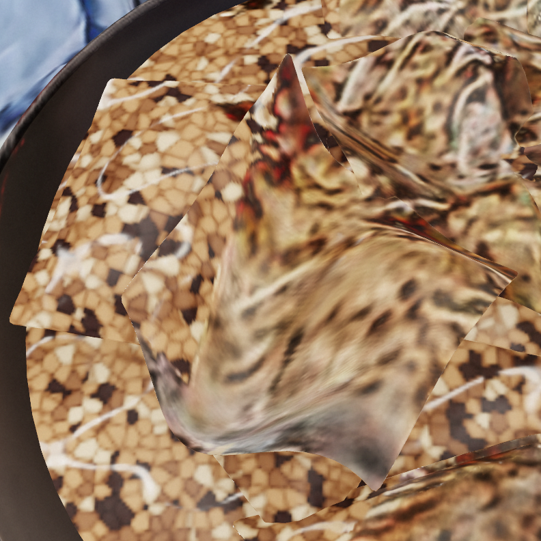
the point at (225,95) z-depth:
52.7 cm
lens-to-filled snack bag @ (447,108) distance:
51.4 cm
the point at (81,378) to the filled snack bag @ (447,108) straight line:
16.7 cm
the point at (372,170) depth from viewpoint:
49.1 cm
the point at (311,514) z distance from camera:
46.9 cm
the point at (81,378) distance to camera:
52.0 cm
